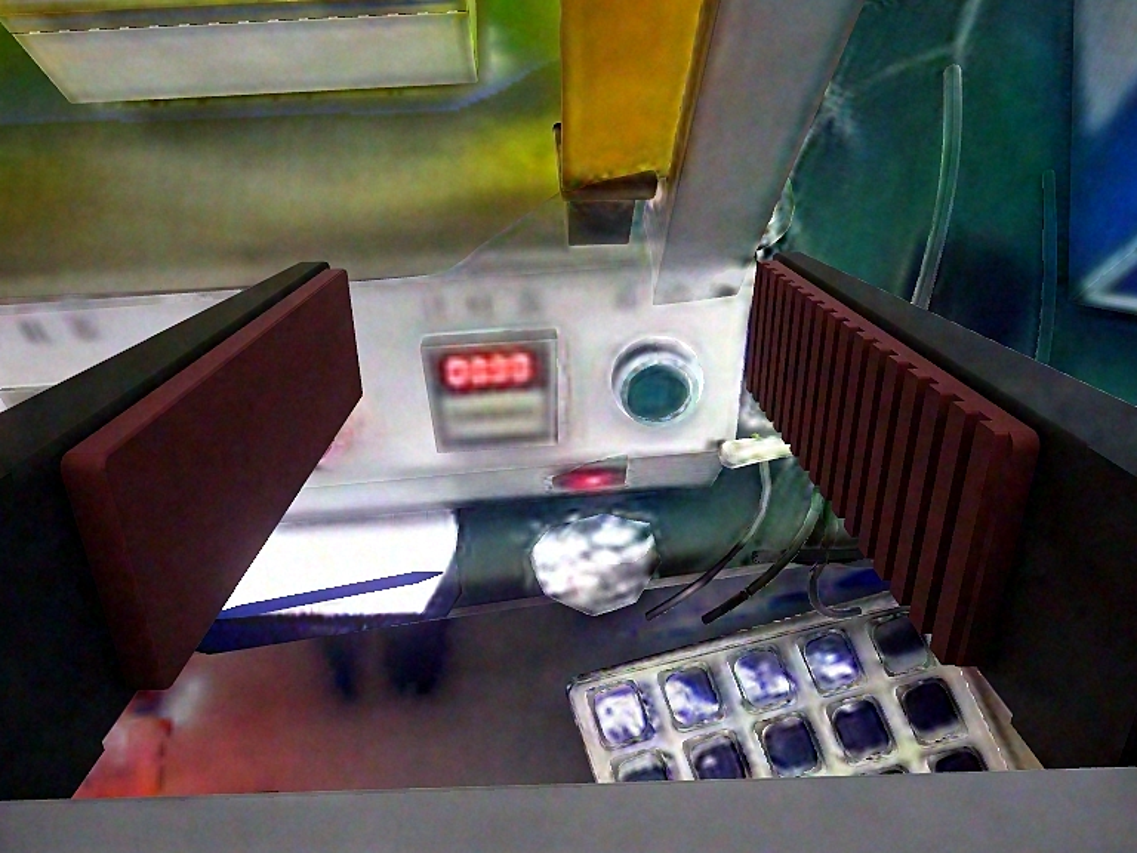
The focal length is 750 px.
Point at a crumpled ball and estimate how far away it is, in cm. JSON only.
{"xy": [601, 545], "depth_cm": 35.7}
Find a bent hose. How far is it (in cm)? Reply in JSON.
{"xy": [951, 117], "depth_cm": 41.3}
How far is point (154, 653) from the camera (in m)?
0.06
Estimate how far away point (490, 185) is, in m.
0.27
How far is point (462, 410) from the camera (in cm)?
28.5
